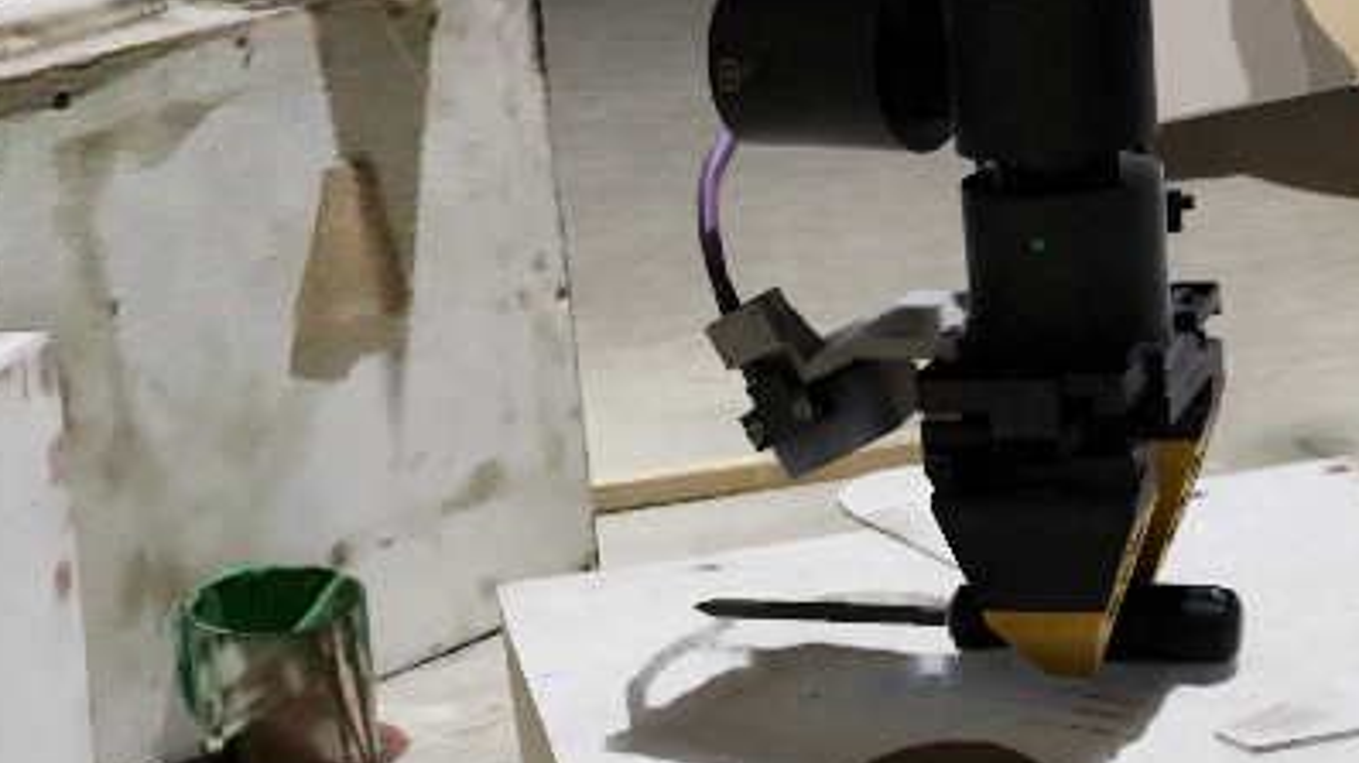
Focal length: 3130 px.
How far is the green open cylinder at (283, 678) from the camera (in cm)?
175.8
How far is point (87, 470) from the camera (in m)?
1.74
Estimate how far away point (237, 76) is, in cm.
174.7
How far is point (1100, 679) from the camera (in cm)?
92.6
